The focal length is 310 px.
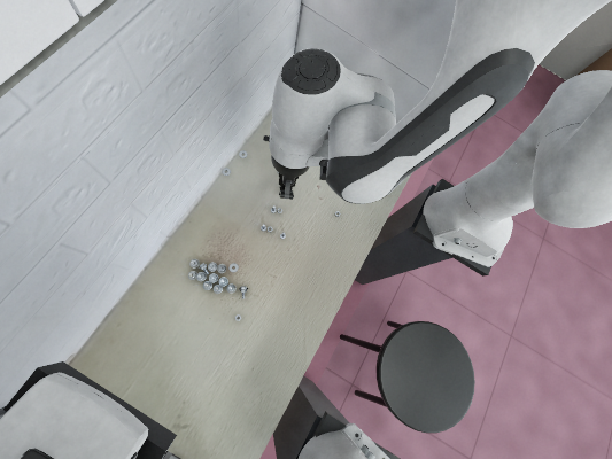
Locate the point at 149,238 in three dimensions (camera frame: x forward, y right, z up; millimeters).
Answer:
(601, -308, -17)

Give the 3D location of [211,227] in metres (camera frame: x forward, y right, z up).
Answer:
(0.693, -0.214, 0.004)

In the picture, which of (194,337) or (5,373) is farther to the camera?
(194,337)

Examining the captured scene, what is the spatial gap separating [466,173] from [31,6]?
6.201 ft

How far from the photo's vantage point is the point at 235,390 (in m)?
0.612

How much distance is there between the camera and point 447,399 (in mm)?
946

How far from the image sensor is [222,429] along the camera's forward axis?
0.591 m

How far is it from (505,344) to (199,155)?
1.648 meters

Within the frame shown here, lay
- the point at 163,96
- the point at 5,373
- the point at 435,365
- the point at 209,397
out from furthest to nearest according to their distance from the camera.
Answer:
the point at 435,365 > the point at 209,397 > the point at 5,373 > the point at 163,96

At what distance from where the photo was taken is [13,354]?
42.5cm

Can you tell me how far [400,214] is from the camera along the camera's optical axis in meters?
0.962

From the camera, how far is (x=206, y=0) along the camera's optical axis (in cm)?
37.4

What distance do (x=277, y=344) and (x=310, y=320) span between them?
8.7 centimetres

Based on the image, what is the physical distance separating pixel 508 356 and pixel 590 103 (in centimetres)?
143.5

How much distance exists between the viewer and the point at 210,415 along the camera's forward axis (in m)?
0.594

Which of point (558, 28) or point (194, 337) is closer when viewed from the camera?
point (558, 28)

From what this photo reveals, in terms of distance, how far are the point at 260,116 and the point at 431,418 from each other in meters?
0.991

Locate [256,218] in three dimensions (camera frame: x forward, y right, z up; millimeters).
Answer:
(716, -116, 26)

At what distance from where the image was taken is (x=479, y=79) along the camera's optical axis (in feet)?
0.876

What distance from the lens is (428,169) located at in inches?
67.59

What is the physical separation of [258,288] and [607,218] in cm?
58.4

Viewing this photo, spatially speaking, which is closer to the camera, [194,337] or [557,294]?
[194,337]

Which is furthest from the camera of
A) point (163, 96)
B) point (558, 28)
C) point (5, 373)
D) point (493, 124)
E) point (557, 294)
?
point (493, 124)
